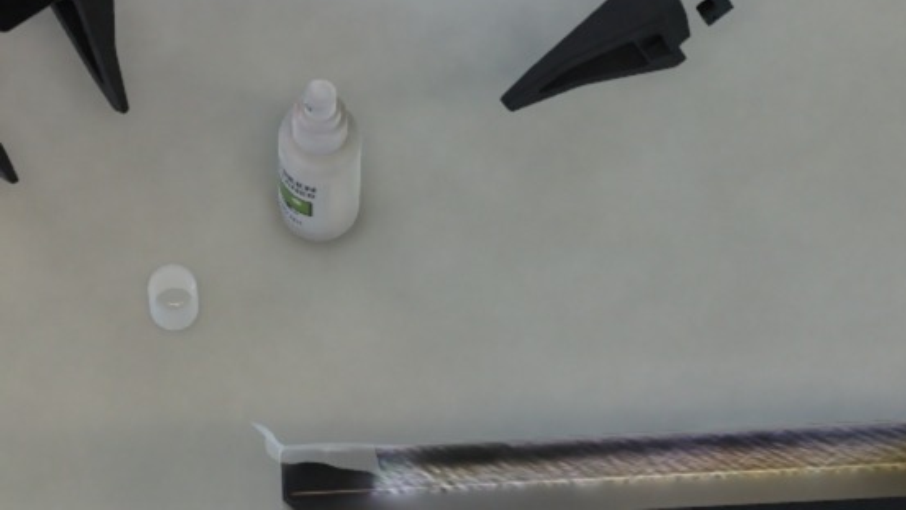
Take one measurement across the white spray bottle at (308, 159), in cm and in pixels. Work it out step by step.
Actual span: about 3.6 cm
Edges: (278, 159), (360, 159)
Span in pixels = 360 - 278 = 82 px
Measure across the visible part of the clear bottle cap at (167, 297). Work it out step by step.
Actual span: about 2.2 cm
Edges: (149, 299), (198, 294)
Span in pixels = sqrt((198 - 149)^2 + (299 - 294)^2) = 49 px
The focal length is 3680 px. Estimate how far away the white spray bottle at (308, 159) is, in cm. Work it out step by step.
Distance from the camera = focal length * actual span / span in pixels = 3680 * 3.6 / 82 = 161.6 cm
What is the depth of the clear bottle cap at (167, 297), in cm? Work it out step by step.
Distance from the camera = focal length * actual span / span in pixels = 3680 * 2.2 / 49 = 165.2 cm
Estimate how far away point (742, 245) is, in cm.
167.5
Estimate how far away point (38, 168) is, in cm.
167.1
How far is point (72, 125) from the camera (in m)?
1.681
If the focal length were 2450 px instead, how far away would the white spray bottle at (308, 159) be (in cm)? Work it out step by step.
Distance from the camera = focal length * actual span / span in pixels = 2450 * 3.6 / 82 = 107.6 cm
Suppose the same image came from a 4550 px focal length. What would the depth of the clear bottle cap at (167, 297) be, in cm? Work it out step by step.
Distance from the camera = focal length * actual span / span in pixels = 4550 * 2.2 / 49 = 204.3 cm
